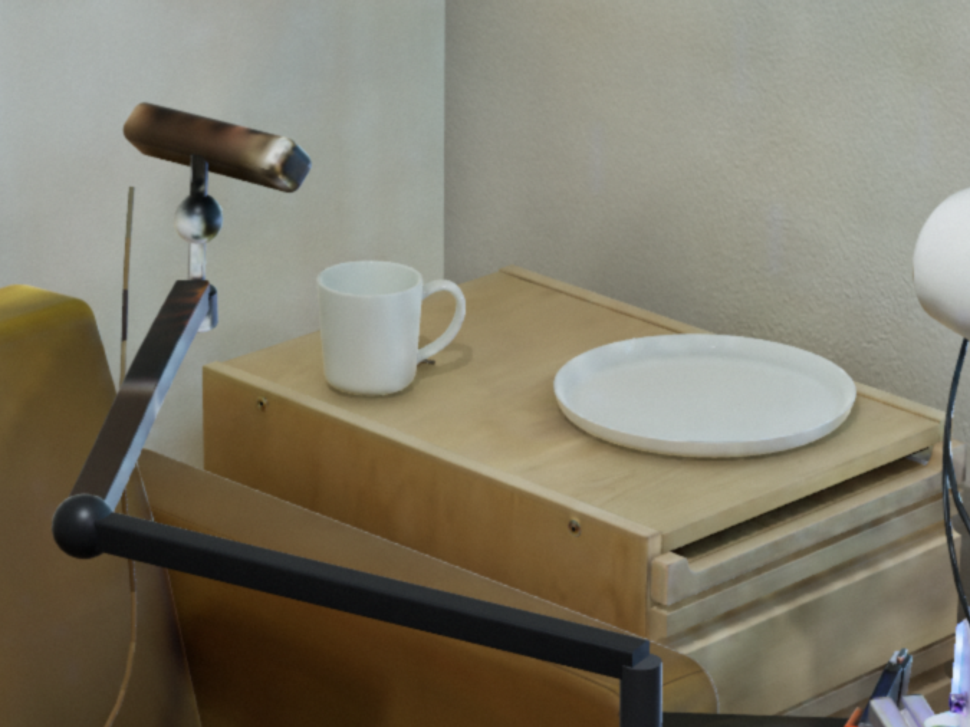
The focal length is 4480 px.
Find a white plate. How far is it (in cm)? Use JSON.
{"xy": [808, 397], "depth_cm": 393.7}
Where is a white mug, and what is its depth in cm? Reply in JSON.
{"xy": [359, 328], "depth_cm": 389.2}
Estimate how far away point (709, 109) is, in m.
4.17
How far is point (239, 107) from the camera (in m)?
4.21
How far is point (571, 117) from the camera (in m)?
4.29
